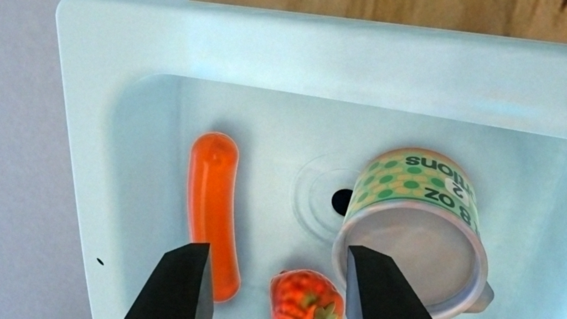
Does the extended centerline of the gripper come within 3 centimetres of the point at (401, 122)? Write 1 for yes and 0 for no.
0

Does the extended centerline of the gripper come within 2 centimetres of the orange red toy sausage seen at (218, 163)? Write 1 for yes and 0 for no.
0

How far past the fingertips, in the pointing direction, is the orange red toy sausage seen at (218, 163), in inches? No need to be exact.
Roughly 4 inches ahead of the tips.

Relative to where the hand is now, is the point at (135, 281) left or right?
Confirmed: left.

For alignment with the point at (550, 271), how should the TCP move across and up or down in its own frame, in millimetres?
To line the gripper up with the point at (550, 271) in its own frame, it should move 123 millimetres to the right and 49 millimetres down.

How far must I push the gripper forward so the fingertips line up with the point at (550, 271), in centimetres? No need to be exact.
Around 6 centimetres forward.

